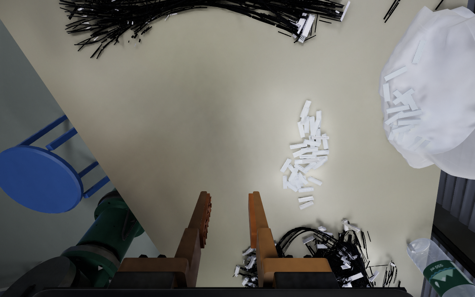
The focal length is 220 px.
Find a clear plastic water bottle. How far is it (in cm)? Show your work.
Pixel: (436, 271)
Edges: (429, 282), (451, 261)
Span in pixels = sqrt((451 - 429)**2 + (282 - 261)**2) = 30 px
Physical span ~ 6.7 cm
Distance = focal length * physical span / span in pixels = 220 * 6.7 / 30 = 49.1 cm
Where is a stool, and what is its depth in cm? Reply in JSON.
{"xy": [55, 179], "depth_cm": 78.4}
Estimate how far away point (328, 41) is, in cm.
32.8
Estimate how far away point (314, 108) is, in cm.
37.6
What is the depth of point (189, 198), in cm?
46.7
